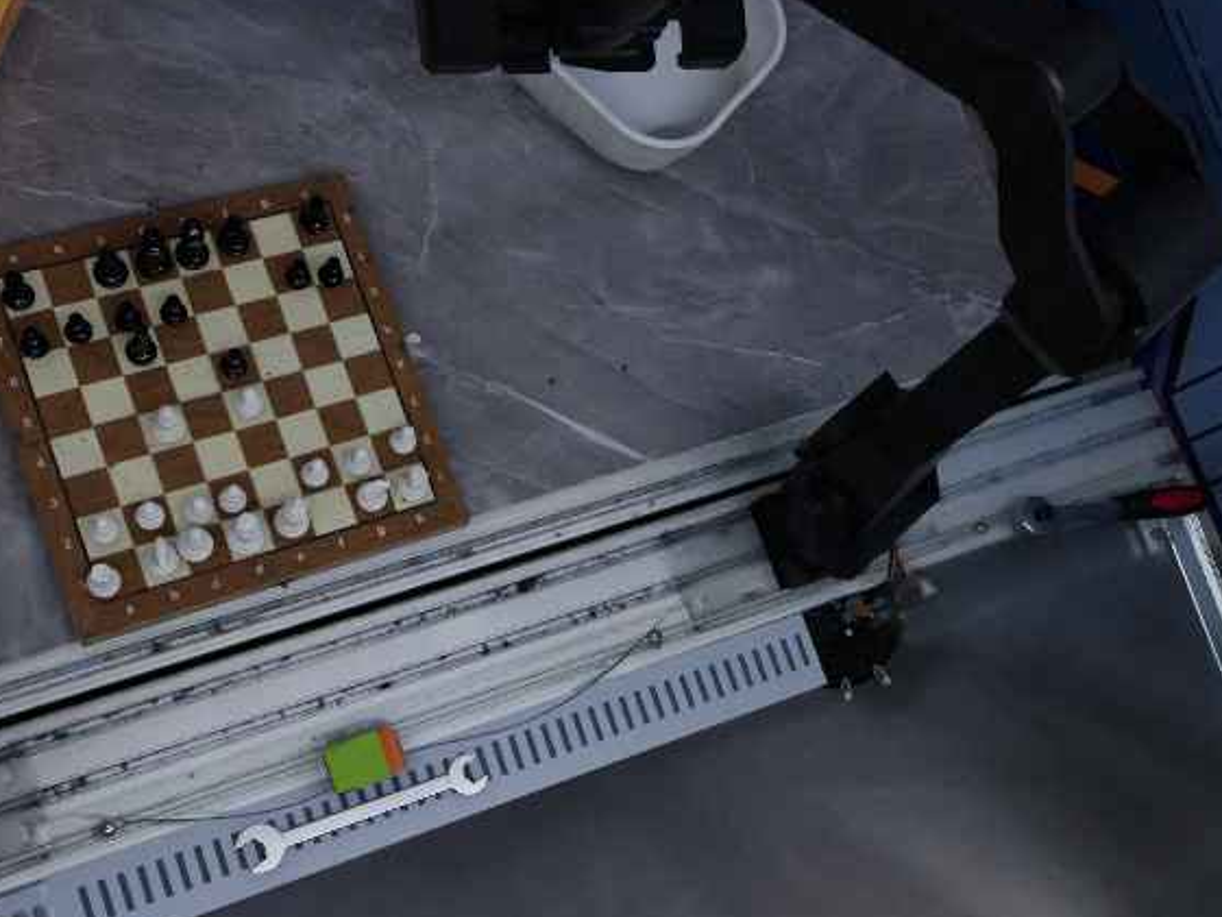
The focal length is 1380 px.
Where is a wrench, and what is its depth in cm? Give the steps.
Location: (445, 780)
Endpoints: (263, 846), (463, 772)
Size in the image = sqrt((463 - 263)^2 + (846 - 772)^2) = 213 px
Actual size: about 12.4 cm
Distance = focal length * actual size / size in the image = 1380 * 12.4 / 213 = 80.3 cm
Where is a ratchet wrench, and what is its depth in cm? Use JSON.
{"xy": [1029, 523], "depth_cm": 96.4}
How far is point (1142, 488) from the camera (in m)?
1.017
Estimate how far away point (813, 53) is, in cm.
101.7
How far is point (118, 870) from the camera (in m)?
0.779
